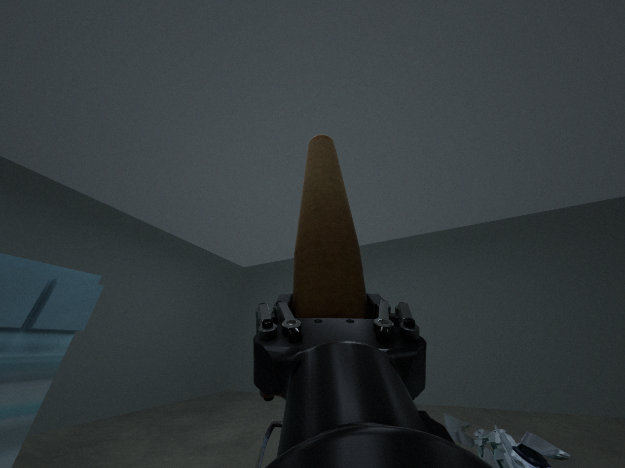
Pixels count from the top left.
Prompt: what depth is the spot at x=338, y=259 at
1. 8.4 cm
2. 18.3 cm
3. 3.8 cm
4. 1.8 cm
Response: 2.

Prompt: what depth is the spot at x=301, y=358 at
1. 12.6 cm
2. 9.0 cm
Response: 2.

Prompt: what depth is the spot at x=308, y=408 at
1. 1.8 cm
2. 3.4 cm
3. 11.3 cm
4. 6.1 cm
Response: 4.

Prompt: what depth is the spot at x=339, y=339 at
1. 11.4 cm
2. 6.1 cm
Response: 1.

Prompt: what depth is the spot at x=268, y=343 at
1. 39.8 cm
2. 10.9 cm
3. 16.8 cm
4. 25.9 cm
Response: 2.

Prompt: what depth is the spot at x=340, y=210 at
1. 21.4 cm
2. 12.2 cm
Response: 1.

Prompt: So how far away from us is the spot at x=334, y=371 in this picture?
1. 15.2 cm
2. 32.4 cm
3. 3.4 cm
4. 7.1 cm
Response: 4.

